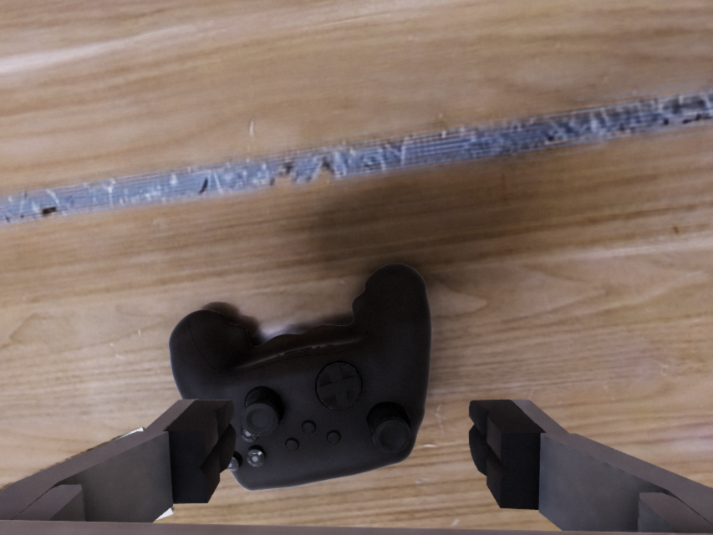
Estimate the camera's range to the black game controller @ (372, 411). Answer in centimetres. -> 15.2 cm
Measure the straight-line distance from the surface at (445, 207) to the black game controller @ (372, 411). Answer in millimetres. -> 129 mm
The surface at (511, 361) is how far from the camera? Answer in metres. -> 0.197 m
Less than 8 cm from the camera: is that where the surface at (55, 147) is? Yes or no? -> No
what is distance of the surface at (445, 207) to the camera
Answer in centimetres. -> 19.3 cm
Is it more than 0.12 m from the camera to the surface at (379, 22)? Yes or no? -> Yes
